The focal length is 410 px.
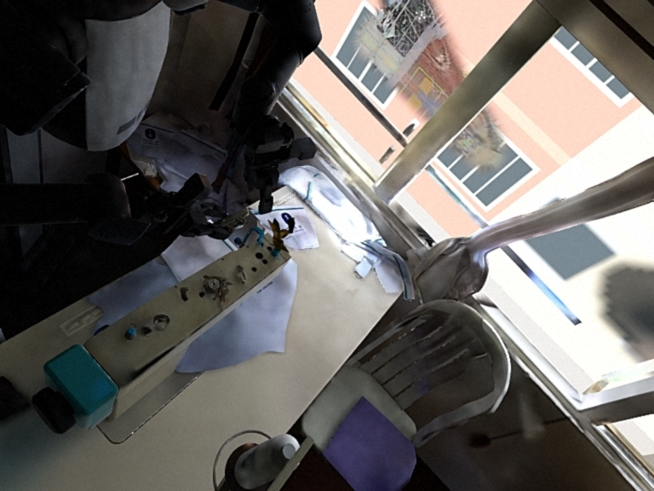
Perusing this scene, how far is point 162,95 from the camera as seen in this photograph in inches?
68.47

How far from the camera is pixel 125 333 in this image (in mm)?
695

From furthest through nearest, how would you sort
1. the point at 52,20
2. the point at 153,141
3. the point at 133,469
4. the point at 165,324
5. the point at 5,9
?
the point at 153,141
the point at 133,469
the point at 165,324
the point at 52,20
the point at 5,9

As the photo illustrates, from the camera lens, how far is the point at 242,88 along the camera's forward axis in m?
0.857

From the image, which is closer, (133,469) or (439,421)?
(133,469)

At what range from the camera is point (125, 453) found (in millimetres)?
794

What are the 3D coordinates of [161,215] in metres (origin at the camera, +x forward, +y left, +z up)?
(0.873, 0.356, 0.065)

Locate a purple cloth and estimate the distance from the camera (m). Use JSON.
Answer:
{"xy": [390, 462], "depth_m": 1.391}

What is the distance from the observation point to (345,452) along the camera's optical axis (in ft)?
4.433

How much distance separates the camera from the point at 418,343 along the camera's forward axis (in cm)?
149.2

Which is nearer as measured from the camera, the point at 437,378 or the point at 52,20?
the point at 52,20

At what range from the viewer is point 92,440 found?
0.780 meters

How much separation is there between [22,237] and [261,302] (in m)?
0.716

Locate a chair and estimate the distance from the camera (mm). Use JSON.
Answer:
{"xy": [477, 342], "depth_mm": 1406}

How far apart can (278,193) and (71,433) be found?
2.843 feet

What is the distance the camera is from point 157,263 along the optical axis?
3.378 ft

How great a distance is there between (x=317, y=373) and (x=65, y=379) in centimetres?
60.6

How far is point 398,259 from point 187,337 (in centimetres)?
84.9

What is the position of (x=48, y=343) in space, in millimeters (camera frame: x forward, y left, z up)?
(831, 568, -199)
